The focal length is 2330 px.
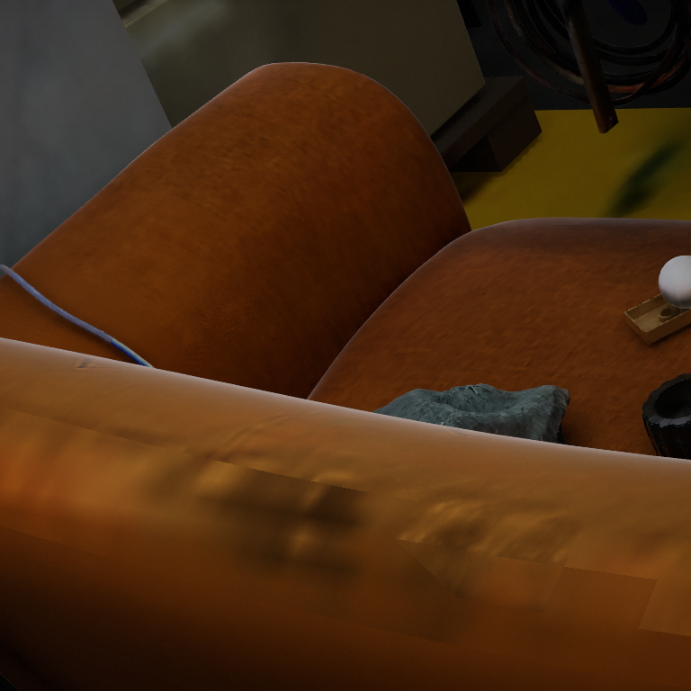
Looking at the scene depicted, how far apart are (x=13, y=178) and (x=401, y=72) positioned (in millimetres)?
1067

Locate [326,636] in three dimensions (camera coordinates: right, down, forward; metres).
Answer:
(-0.006, 0.096, 0.772)

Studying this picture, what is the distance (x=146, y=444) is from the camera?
2.874 feet

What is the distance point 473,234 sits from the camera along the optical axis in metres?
1.885

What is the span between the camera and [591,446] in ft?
5.015

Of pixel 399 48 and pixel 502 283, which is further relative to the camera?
pixel 399 48

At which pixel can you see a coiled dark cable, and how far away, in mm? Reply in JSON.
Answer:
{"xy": [562, 72], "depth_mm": 1722}

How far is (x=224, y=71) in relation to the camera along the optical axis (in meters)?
2.646

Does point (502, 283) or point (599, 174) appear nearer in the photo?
point (502, 283)

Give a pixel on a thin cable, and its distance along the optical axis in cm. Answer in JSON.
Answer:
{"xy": [126, 351], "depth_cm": 167.3}

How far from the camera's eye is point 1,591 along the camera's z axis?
91.8 cm

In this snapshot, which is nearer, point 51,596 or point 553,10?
point 51,596

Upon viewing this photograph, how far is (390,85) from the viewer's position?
2852 mm

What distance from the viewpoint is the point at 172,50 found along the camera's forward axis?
101.81 inches

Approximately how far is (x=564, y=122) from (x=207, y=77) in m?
0.618

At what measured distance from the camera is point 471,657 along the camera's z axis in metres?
0.724

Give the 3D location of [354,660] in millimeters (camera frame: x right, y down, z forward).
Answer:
(3, 103, 762)

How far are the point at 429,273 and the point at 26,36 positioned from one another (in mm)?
380

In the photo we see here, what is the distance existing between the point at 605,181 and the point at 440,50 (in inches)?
10.47
